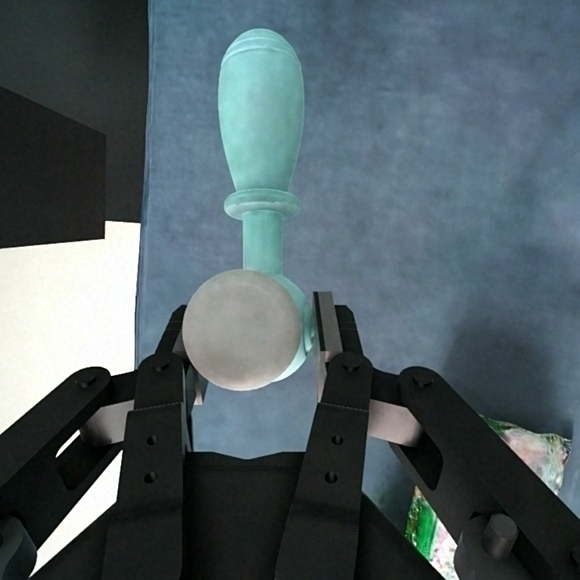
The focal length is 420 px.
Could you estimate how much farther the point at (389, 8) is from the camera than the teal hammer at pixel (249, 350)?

I'd say 120mm.

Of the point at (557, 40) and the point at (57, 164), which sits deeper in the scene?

the point at (57, 164)

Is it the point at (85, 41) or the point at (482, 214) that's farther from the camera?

The point at (85, 41), it's more distant.

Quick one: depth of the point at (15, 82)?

The camera is 740mm from the point at (15, 82).

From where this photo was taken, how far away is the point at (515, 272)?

255mm from the camera.

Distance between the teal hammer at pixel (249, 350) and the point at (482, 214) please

Straight line: 196mm.

